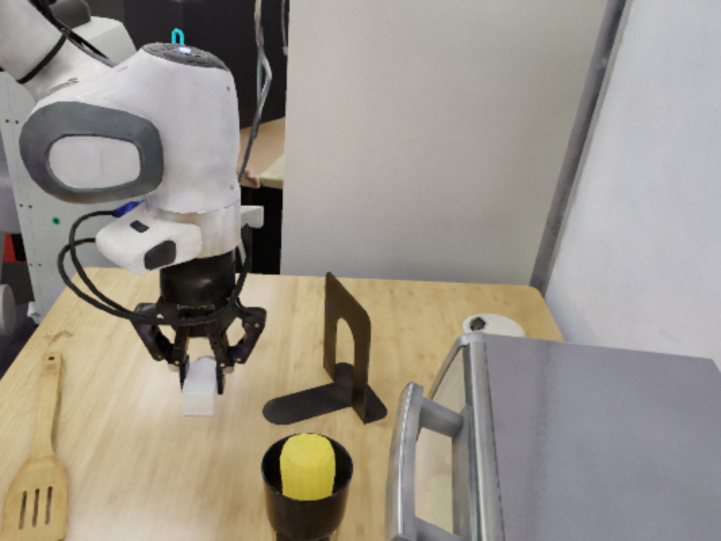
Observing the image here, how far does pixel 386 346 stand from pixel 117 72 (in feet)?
1.75

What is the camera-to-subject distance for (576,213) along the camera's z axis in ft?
3.35

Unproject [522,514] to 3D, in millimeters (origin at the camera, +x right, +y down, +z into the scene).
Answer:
(91, 137, 371)

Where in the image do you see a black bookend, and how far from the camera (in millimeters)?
(298, 410), 791 millimeters

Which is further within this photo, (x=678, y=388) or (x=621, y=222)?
(x=621, y=222)

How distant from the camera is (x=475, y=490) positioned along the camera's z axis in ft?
1.27

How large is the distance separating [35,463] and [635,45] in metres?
0.89

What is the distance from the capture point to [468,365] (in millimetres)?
497

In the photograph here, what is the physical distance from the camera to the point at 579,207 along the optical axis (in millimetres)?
1014

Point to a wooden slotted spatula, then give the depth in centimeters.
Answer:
[35,474], 66.6 centimeters

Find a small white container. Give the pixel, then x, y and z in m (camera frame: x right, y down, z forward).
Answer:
[202,372], at (-0.170, 0.110, 0.697)

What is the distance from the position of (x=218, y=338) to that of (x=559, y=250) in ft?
2.06

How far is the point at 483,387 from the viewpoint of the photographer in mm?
469

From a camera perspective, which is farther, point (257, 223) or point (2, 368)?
point (2, 368)

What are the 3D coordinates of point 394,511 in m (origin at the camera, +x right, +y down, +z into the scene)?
(0.018, 0.131, 0.355)

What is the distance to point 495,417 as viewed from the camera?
0.44 metres

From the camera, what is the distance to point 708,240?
70.3 cm

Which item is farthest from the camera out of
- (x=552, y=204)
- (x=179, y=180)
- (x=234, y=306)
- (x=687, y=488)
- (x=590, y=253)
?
(x=552, y=204)

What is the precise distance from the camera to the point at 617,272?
886mm

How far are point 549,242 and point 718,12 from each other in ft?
1.46
